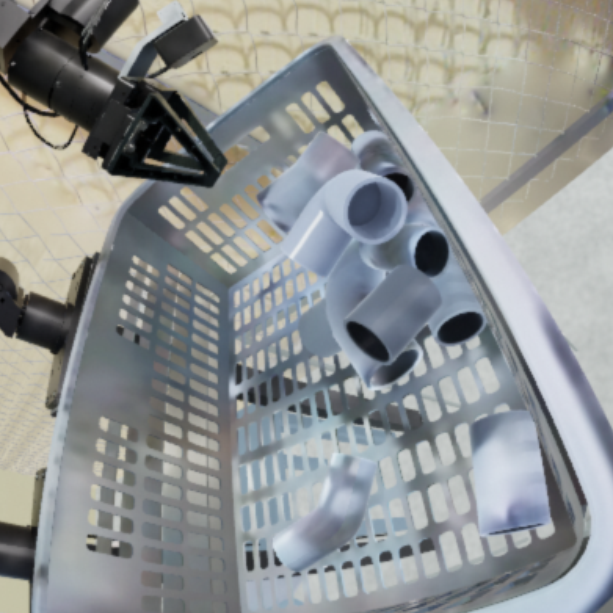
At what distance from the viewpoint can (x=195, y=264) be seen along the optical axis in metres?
0.516

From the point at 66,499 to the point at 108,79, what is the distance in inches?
12.18

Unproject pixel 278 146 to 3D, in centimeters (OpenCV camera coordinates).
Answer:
(-2.9, -16.1, 42.3)

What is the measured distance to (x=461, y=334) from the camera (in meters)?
0.317

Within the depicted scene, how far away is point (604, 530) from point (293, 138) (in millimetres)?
414

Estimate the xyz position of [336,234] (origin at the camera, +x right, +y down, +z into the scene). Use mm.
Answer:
(23, -56, 335)

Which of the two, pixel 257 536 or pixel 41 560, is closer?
pixel 41 560

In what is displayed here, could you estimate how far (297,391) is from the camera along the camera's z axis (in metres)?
0.394

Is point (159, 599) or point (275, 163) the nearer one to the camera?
point (159, 599)

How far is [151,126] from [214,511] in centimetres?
31.7

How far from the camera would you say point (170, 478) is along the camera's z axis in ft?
1.084

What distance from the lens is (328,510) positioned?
0.274 meters

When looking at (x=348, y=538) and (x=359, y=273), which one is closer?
(x=348, y=538)

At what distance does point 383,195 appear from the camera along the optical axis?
32.3 centimetres

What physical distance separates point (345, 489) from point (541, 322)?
0.204 m

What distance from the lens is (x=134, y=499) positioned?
0.293 metres

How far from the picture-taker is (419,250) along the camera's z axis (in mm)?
302
